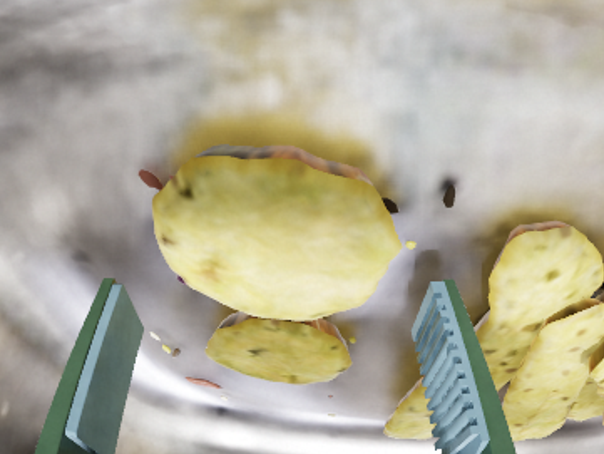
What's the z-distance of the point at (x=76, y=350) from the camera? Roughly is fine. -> 3 in.
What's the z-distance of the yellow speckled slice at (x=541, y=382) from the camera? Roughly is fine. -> 6 in.
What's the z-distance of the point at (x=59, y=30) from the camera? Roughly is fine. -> 3 in.
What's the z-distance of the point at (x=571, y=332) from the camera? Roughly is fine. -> 5 in.
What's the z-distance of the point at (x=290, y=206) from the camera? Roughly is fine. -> 4 in.
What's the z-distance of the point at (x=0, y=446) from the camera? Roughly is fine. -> 5 in.
